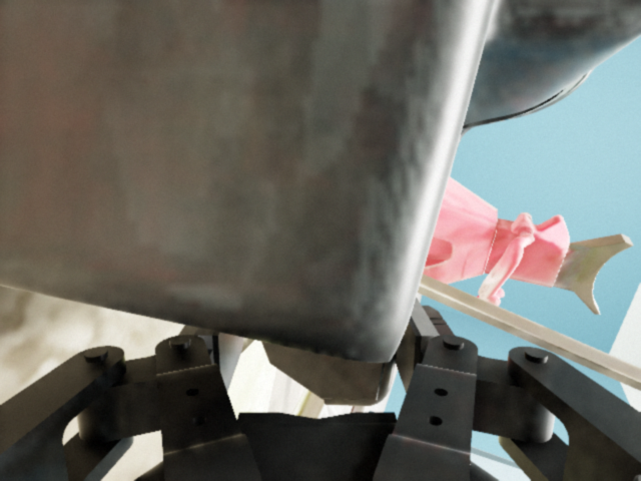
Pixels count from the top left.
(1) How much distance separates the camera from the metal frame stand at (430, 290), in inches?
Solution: around 14.9in
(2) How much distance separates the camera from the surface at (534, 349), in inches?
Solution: around 4.2in
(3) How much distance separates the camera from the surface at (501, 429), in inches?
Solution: around 4.2in
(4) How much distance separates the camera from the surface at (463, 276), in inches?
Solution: around 20.3in
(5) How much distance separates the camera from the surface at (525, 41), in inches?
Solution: around 3.6in
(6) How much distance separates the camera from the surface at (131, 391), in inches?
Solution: around 4.0in
